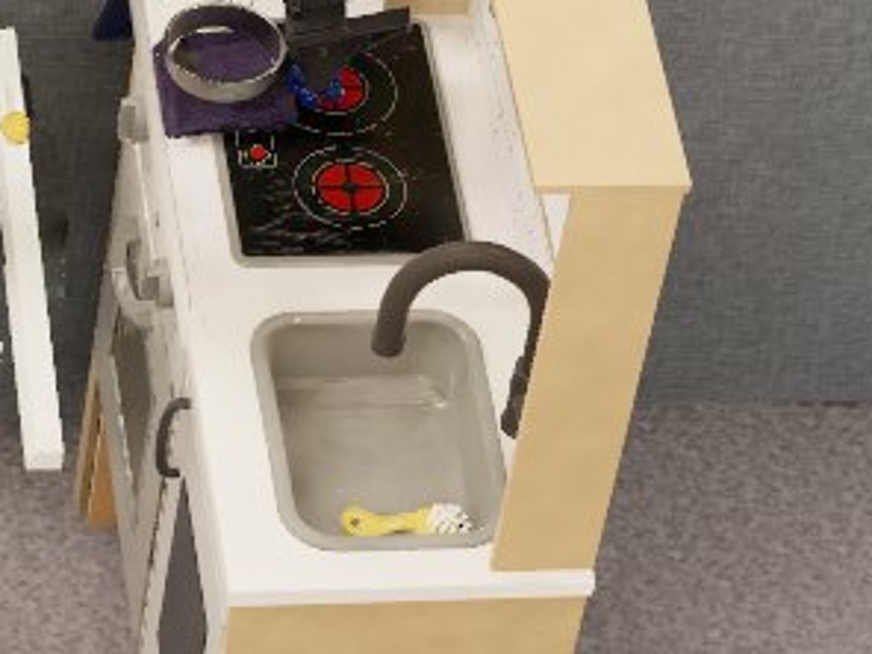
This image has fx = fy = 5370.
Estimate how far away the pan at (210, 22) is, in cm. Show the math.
Actual span ≈ 9.2 cm
Edge pixels: (162, 40), (273, 21)
Span in the image = √((273 − 162)² + (40 − 21)²) = 113 px
Depth = focal length × actual span ÷ span in the image = 5370 × 9.2 ÷ 113 = 437.2 cm
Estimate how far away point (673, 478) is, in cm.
503.3
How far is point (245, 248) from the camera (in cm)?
425.5
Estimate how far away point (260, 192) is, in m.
4.302
